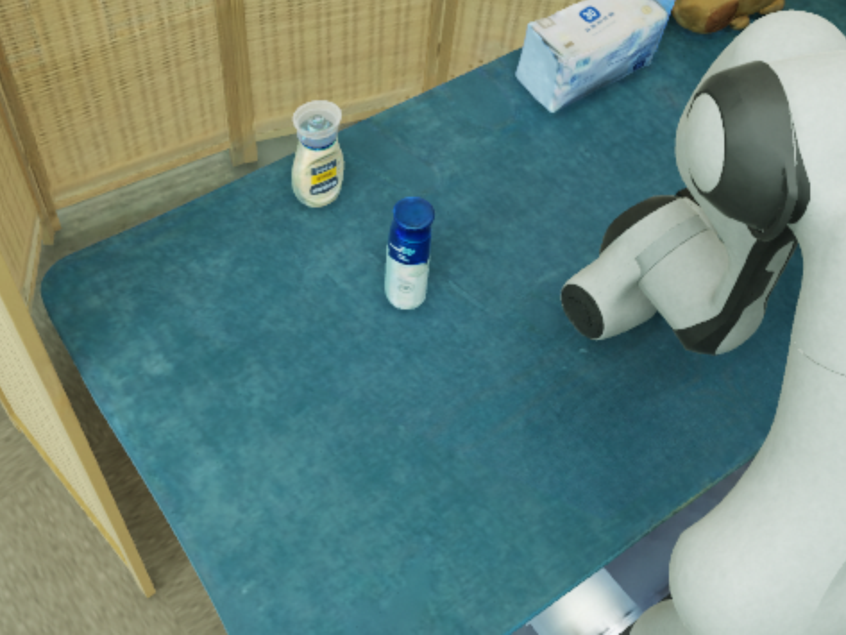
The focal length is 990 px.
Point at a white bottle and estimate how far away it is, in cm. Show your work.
Location: (322, 181)
Edge pixels: (291, 171), (343, 171)
Span in the image = 343 - 291 = 52 px
Physical span: about 7.2 cm
Depth = focal length * physical span / span in the image = 990 * 7.2 / 52 = 137.1 cm
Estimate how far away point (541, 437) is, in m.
1.175
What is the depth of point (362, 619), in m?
1.045
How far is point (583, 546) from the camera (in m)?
1.106
